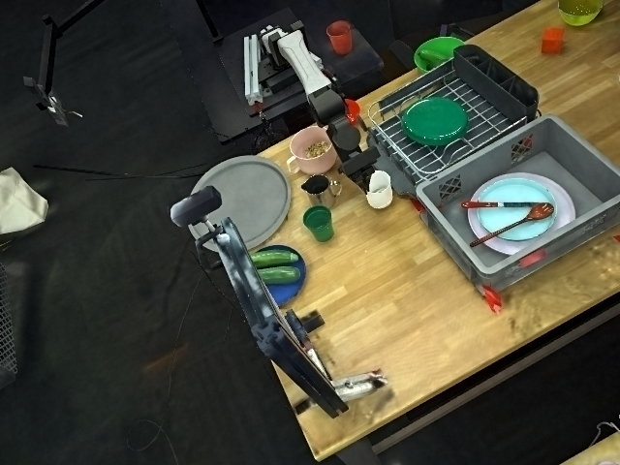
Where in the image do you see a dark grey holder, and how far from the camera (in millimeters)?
(512, 87), 1404 millimeters

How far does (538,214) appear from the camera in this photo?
1.305 m

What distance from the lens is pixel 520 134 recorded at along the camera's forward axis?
1.320 metres

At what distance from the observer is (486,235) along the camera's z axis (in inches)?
50.34

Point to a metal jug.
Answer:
(314, 187)

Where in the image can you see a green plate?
[429, 113]

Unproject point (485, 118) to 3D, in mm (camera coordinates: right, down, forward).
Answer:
(480, -311, 1460)

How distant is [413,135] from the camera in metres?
1.440

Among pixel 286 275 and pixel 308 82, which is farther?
pixel 286 275

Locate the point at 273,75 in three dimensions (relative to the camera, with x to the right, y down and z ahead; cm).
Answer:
(-11.7, -50.9, 173.0)

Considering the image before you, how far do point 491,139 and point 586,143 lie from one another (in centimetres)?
21.2

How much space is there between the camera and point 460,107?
1.473m

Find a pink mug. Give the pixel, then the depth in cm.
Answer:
(320, 165), 151.8 cm

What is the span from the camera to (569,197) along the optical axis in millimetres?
1297

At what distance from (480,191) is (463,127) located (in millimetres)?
183

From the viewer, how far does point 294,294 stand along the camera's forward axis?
134.7cm

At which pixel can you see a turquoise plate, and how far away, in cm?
(530, 190), 135.1 cm

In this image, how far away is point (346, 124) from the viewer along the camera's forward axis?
1.210 m

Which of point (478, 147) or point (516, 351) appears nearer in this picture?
point (478, 147)

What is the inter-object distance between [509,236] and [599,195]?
235 mm

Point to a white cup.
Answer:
[378,178]

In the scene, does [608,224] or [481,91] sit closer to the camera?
[608,224]

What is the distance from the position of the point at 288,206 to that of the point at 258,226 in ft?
0.333
